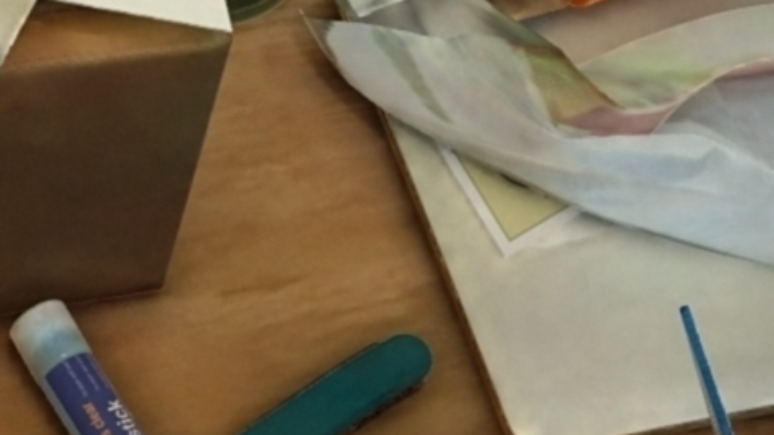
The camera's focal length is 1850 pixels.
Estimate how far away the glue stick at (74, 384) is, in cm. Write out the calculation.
True size ≈ 2.2 cm
Edge pixels: (48, 400), (101, 368)
Apparent size = √((101 - 48)² + (400 - 368)²) = 62 px
Distance = focal length × true size / apparent size = 1850 × 2.2 / 62 = 65.6 cm
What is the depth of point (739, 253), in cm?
73.7
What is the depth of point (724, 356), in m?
0.711
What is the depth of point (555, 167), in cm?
73.1
